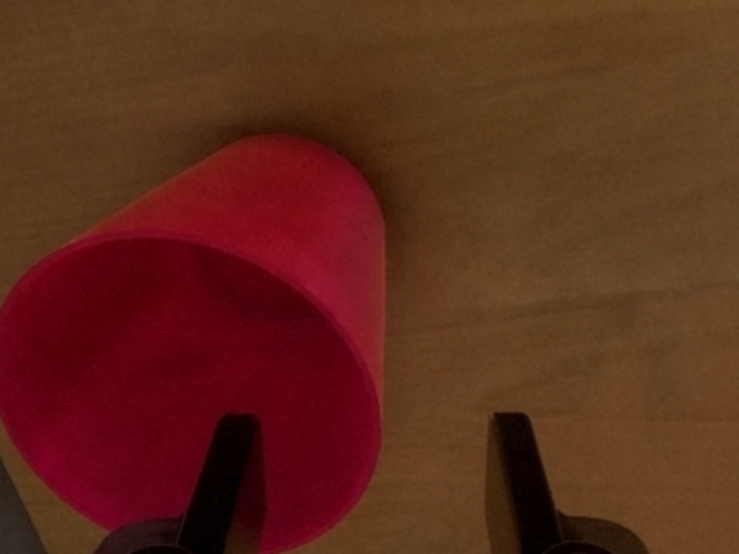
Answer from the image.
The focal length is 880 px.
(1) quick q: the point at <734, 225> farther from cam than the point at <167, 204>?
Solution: yes
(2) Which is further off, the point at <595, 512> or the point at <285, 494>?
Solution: the point at <595, 512>
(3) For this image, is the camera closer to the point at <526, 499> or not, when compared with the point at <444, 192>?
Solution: yes
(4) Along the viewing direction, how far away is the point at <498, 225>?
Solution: 234 mm
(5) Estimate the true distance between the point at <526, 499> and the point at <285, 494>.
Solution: 82 mm
